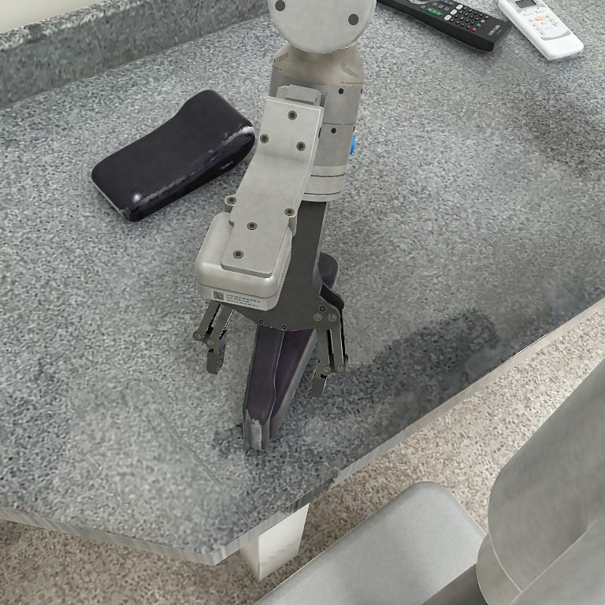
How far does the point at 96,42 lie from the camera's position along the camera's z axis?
77.4 cm

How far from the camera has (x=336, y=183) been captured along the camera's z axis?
1.377 feet

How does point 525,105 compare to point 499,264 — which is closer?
point 499,264

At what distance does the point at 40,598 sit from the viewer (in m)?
1.350

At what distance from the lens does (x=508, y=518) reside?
0.311 metres

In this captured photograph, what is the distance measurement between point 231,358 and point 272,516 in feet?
0.475

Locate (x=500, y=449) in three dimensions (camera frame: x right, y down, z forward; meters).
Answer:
(0.466, 0.346, 1.568)

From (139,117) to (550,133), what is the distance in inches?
18.93

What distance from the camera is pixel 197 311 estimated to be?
0.629m

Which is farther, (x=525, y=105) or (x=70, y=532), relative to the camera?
(x=525, y=105)

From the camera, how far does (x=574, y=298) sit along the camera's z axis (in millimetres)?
661

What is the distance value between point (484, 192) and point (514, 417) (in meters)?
1.019

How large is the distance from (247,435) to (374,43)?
1.855ft

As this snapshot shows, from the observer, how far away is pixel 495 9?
91.8 centimetres

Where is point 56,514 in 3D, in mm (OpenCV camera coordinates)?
(-193, 166, 521)

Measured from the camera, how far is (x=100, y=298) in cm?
63.0

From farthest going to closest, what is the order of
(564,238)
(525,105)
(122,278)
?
1. (525,105)
2. (564,238)
3. (122,278)
